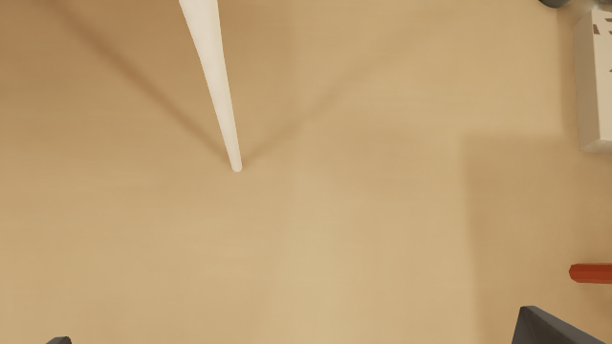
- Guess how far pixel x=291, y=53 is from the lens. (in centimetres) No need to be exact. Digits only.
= 107
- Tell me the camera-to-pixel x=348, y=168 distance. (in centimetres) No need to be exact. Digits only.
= 100
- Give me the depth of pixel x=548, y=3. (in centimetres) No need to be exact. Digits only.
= 116
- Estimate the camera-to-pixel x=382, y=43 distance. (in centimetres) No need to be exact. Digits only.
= 110
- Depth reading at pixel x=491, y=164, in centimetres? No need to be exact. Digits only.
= 103
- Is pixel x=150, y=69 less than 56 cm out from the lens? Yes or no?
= No.
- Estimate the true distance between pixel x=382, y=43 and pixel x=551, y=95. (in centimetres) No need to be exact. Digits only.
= 42
